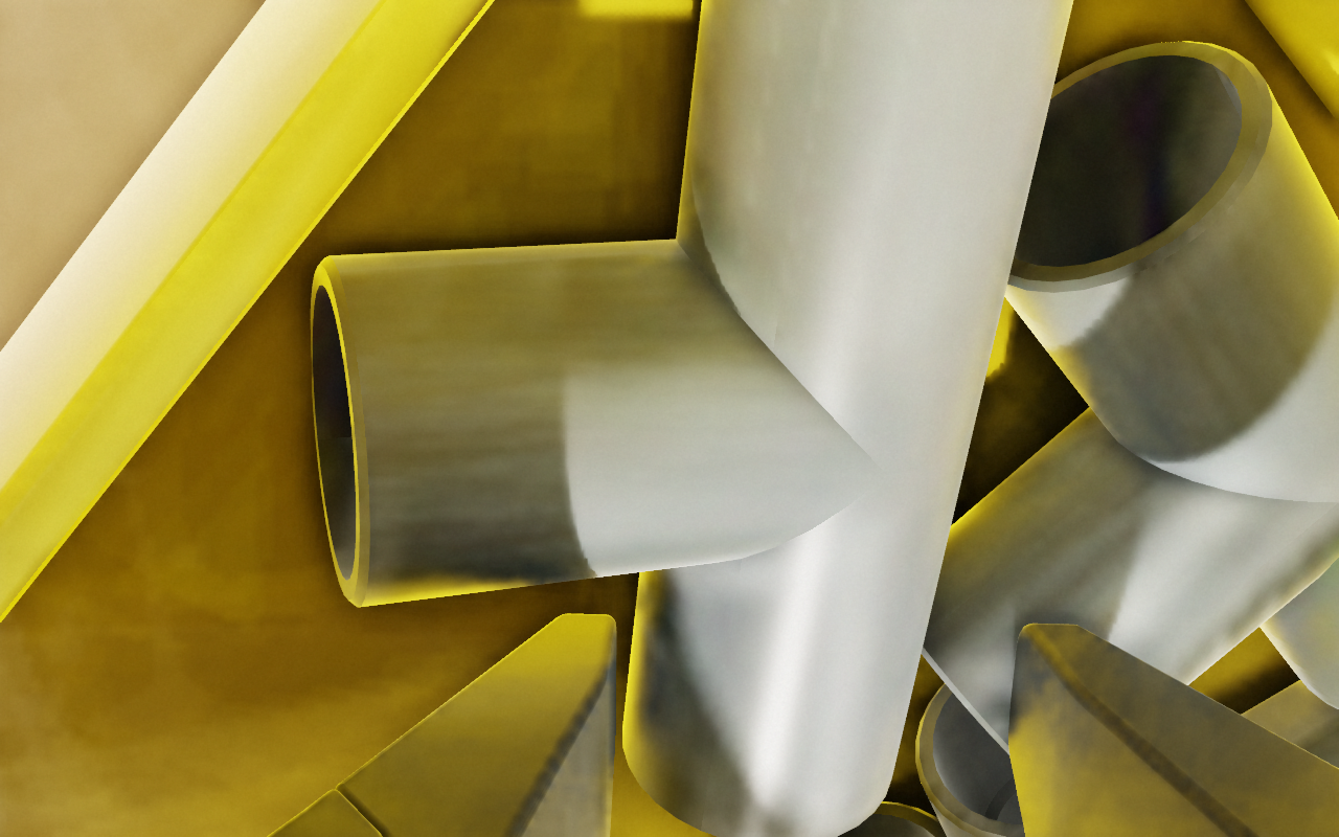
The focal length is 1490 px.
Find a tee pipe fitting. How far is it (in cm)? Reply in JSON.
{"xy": [707, 386], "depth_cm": 8.8}
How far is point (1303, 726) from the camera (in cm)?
14.4
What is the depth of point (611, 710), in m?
0.103
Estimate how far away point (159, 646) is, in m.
0.106
